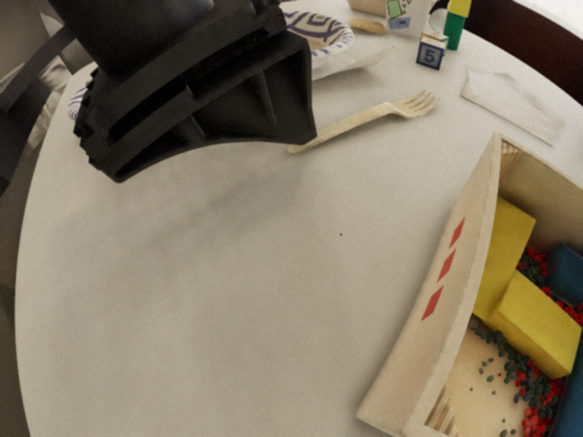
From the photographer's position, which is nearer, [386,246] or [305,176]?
[386,246]

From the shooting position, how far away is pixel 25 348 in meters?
0.107

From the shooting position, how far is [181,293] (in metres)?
0.133

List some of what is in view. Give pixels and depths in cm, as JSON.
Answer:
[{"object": "white paper napkins", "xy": [539, 120], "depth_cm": 21.6}, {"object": "yellow block", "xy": [524, 312], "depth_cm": 9.3}, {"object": "green block", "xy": [453, 25], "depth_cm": 28.9}, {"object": "wooden fork", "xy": [402, 111], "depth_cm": 21.1}]

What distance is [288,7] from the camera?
45.7 centimetres

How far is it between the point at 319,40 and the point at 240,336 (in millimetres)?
322

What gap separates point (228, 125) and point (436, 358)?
12.9 cm

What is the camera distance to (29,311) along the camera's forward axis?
0.122m

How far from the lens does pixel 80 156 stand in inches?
8.22

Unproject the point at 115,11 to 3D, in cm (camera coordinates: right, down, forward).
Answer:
(-5.8, -6.8, 6.1)

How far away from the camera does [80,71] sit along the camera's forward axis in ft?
1.232

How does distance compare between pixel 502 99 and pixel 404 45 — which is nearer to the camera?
pixel 502 99

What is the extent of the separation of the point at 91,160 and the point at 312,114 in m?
0.117

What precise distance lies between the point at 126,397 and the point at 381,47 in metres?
0.426

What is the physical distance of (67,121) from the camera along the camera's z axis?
25.6 cm

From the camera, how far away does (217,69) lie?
0.103m

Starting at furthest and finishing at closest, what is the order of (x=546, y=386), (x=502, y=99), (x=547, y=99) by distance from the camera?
(x=547, y=99)
(x=502, y=99)
(x=546, y=386)

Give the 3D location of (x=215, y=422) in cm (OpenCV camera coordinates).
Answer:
(-3.3, 8.9, 9.6)
